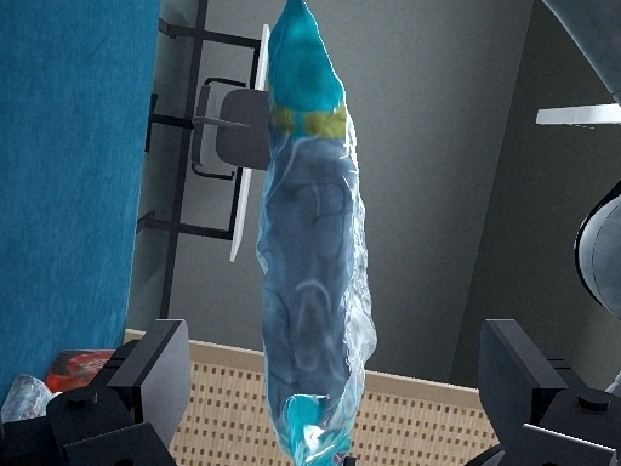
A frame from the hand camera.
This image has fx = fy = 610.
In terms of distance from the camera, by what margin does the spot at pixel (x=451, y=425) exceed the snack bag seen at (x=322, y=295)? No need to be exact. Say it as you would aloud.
eighty-nine centimetres

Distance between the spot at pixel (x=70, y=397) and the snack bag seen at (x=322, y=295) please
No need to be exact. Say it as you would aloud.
fourteen centimetres

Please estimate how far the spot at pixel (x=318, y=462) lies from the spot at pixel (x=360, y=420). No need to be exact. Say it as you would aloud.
ninety centimetres

